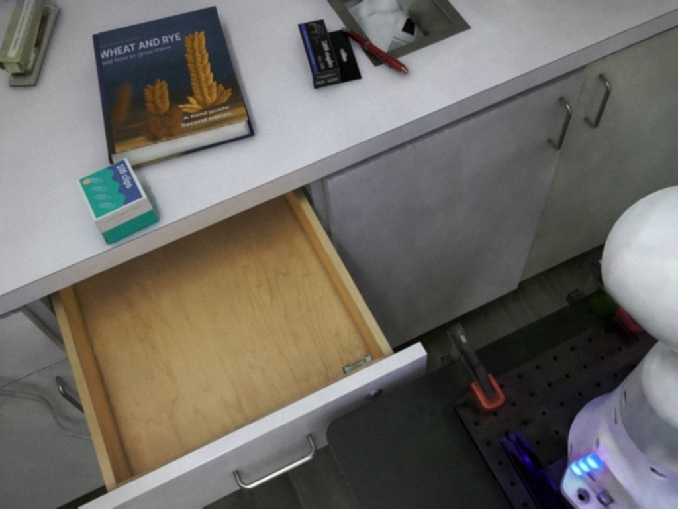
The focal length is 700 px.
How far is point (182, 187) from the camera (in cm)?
94.4
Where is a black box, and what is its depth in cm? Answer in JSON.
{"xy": [331, 71], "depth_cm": 99.6}
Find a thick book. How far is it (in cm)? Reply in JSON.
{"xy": [165, 65], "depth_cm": 100.2}
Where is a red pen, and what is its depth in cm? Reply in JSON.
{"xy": [351, 34], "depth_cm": 105.2}
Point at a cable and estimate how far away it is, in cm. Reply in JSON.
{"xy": [34, 397], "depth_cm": 103.3}
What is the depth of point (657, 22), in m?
1.053
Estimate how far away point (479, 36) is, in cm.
104.9
